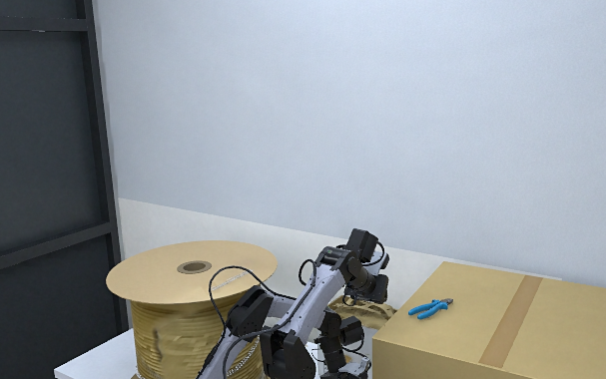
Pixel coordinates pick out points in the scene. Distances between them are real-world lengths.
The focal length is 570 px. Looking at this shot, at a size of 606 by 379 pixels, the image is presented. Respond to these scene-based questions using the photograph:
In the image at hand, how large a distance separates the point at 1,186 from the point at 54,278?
46.3 centimetres

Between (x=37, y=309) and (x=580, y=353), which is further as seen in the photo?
(x=37, y=309)

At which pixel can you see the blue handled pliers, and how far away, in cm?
(438, 305), 139.6 cm

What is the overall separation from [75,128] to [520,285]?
6.451ft

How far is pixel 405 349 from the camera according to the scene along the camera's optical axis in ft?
4.074

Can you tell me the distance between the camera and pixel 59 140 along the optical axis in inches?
98.09

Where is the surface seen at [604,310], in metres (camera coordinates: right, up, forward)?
(0.737, -0.296, 1.358)

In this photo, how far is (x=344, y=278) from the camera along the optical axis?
124.5cm

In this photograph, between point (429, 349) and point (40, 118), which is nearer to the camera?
point (429, 349)

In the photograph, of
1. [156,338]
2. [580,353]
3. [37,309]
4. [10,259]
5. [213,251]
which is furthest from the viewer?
[37,309]

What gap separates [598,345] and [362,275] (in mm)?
530

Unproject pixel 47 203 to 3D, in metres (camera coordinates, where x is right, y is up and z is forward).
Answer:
(-1.086, -0.061, 2.479)

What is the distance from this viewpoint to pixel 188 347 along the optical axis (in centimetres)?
171.3

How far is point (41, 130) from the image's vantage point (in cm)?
241.9

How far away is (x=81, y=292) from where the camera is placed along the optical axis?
263.4 cm

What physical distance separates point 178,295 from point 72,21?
1.385 m

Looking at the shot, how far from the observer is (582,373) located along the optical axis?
1106mm

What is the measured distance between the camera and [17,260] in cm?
232.4
